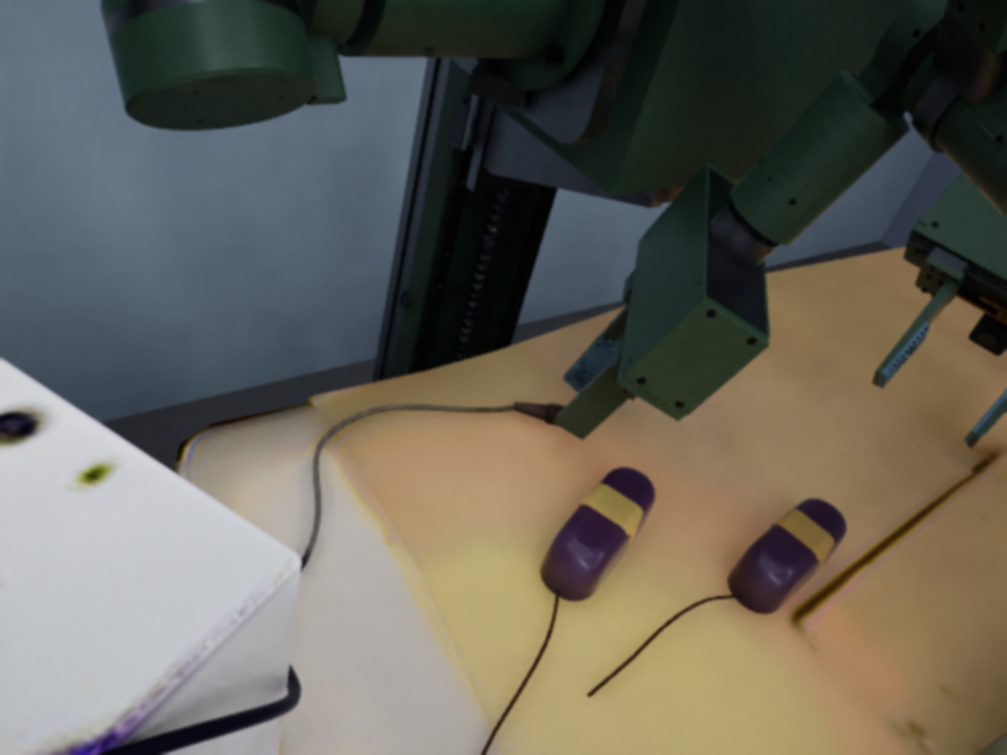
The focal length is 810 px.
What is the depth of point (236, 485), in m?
0.46
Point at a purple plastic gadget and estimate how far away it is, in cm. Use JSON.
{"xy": [765, 579], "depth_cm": 46.4}
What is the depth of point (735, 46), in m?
0.49
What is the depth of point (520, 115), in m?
0.57
